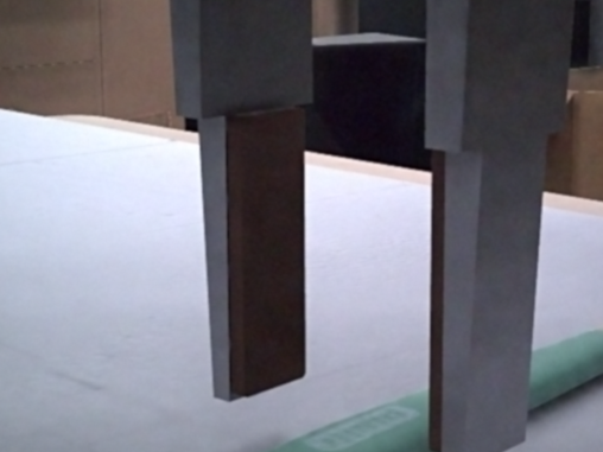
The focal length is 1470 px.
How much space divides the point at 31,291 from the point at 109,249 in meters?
0.045

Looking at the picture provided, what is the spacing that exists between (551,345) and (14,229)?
18.8cm

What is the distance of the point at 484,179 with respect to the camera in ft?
0.659

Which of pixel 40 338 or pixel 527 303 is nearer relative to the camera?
pixel 527 303

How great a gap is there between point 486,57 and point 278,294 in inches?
2.53

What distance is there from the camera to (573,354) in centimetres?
27.3

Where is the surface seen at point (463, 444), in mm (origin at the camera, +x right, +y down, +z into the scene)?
(23, 31, 210)

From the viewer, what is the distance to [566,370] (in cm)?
26.7

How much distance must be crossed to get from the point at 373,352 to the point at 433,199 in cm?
9.6

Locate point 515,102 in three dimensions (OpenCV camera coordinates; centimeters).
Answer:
(3.0, -1.7, 20.3)

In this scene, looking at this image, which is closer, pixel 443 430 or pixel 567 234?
pixel 443 430

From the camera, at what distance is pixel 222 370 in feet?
0.792

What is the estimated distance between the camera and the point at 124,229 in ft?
1.359

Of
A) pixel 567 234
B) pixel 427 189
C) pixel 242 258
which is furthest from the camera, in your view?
pixel 427 189

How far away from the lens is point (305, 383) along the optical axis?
0.279 m

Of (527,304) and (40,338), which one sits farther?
(40,338)

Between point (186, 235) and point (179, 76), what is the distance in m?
0.179

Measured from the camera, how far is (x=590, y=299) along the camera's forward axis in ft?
1.106

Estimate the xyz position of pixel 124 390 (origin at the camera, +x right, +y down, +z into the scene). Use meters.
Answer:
(-0.033, 0.031, 0.276)

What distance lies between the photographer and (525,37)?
0.202m

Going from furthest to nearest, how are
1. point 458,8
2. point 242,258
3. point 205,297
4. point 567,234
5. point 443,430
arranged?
point 567,234, point 205,297, point 242,258, point 443,430, point 458,8

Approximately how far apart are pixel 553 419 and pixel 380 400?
32 mm

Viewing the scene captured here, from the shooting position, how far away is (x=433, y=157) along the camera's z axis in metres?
0.205
